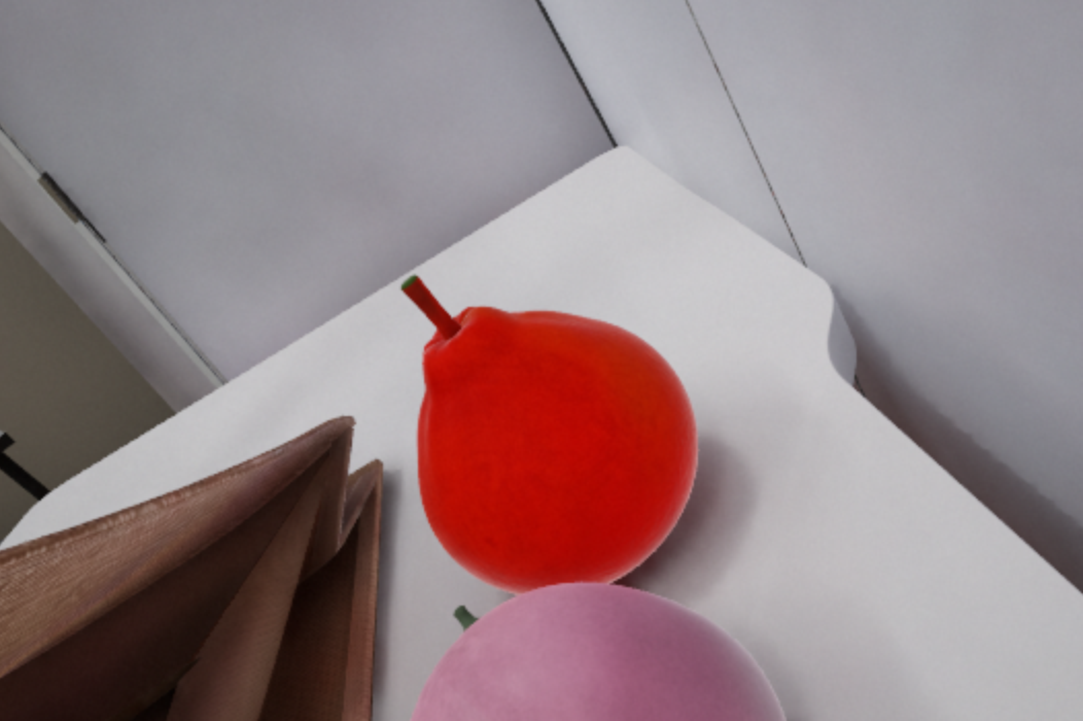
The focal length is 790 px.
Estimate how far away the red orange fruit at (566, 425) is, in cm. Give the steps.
Physical size ≈ 7.7 cm
Edge pixels: (416, 438), (693, 415)
Size in pixels = √((693 - 416)² + (438 - 415)²) = 278 px
Depth = focal length · physical size / size in pixels = 790 · 7.7 / 278 = 21.9 cm
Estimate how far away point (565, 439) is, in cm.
19.9
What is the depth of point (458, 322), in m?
0.222
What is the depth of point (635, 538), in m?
0.206
